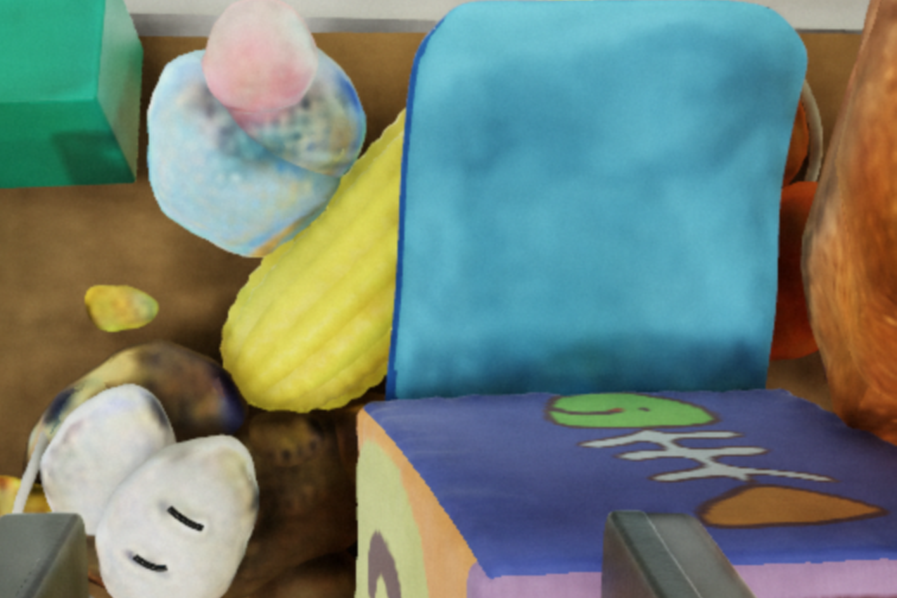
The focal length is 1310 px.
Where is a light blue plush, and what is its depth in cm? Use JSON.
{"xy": [289, 127], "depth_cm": 21.1}
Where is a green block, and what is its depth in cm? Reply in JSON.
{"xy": [6, 75], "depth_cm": 22.1}
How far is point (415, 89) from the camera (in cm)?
20.4
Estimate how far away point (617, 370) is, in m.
0.22
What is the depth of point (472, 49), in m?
0.20
